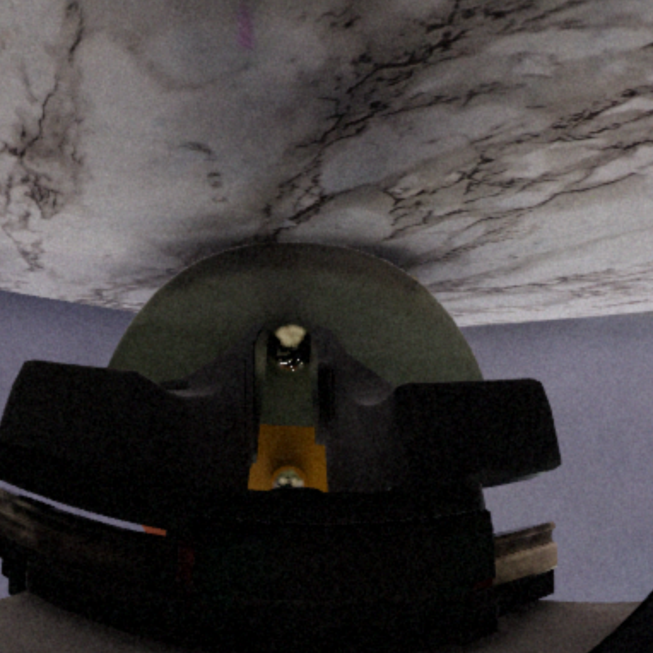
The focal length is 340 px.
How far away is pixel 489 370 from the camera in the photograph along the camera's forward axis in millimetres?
488

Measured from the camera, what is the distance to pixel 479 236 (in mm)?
160

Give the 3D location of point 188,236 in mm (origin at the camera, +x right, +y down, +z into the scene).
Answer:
(-74, -49, 169)

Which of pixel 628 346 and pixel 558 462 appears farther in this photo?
pixel 628 346

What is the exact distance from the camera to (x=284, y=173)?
112 millimetres

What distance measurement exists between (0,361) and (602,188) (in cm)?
60.6

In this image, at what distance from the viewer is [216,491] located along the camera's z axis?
0.027 metres

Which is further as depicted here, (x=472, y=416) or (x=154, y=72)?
(x=154, y=72)

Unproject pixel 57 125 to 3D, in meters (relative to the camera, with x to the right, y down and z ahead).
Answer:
(-0.081, -0.062, 0.068)

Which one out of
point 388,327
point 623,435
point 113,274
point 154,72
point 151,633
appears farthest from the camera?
point 623,435

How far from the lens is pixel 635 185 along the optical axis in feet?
0.289

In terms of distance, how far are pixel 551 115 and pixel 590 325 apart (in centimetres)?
45.6

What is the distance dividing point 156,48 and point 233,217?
0.098 metres

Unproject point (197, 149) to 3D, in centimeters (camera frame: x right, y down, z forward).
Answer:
(-4.1, -5.7, 9.4)

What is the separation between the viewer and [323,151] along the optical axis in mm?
99

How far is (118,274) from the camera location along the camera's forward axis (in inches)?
9.42

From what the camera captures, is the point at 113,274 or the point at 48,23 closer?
the point at 48,23

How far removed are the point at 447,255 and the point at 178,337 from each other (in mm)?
157

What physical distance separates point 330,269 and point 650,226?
0.176m

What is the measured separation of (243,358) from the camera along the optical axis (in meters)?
0.101

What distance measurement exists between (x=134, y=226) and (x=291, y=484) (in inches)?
6.46

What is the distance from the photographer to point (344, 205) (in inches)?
5.40

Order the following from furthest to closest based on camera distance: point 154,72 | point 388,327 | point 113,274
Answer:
point 113,274, point 388,327, point 154,72
